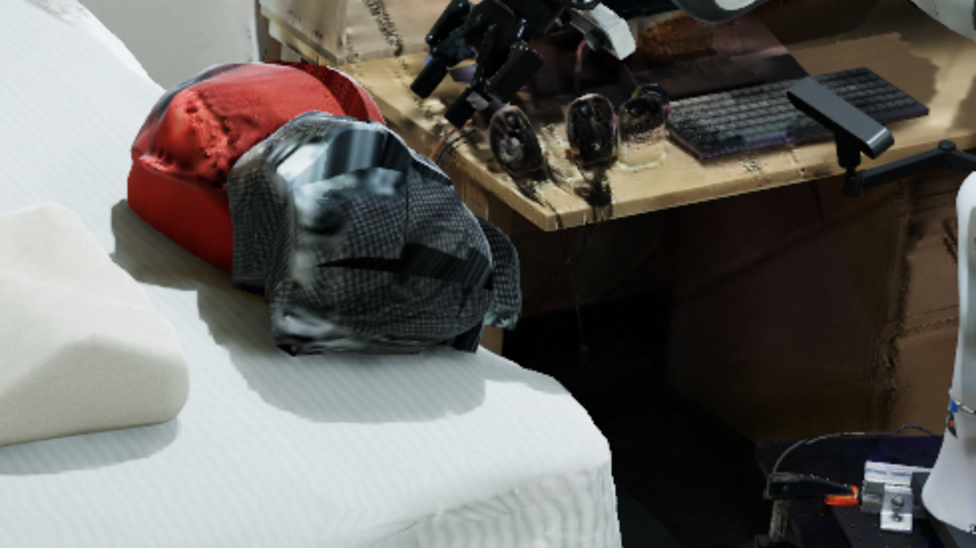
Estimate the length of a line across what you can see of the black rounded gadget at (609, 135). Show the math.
Actual size ~ 14.0 cm
Edge pixels: (581, 161), (653, 96)
Size in pixels = sqrt((653 - 581)**2 + (161 - 96)**2) = 97 px
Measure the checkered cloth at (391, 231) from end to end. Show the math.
Actual size ~ 26.5 cm
Edge pixels: (233, 233), (499, 230)
Size in pixels = sqrt((499 - 233)**2 + (233 - 230)**2) = 266 px
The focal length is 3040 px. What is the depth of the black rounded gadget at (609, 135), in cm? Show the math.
Depth = focal length * actual size / size in pixels = 3040 * 14.0 / 97 = 438.8 cm
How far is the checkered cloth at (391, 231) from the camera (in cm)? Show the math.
Depth = focal length * actual size / size in pixels = 3040 * 26.5 / 266 = 302.9 cm
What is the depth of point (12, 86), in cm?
344.7
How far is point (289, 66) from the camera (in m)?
3.145
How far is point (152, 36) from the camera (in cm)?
486.9
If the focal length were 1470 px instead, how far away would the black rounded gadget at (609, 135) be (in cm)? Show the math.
Depth = focal length * actual size / size in pixels = 1470 * 14.0 / 97 = 212.2 cm
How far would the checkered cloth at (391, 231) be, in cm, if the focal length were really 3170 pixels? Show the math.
Depth = focal length * actual size / size in pixels = 3170 * 26.5 / 266 = 315.8 cm
